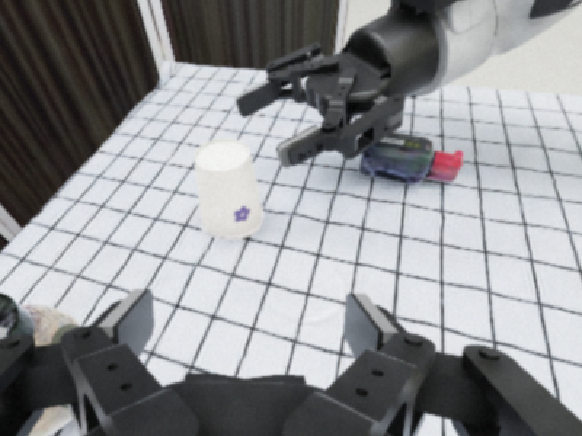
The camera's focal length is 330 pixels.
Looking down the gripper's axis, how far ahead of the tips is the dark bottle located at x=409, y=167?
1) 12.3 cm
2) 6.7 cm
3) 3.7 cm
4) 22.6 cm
4)

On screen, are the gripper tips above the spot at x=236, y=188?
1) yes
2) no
2)

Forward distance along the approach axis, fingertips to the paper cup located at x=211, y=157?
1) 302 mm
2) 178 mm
2)

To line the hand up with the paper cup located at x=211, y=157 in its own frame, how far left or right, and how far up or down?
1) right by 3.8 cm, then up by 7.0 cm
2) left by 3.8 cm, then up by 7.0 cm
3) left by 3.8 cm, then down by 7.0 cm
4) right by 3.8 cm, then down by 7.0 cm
2)

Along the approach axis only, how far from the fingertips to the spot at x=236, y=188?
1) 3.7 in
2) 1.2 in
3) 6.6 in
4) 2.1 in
3)

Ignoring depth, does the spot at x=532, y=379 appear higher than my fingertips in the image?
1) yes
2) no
2)

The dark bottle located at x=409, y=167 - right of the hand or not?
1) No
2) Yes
2)

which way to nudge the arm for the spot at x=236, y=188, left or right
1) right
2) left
2)

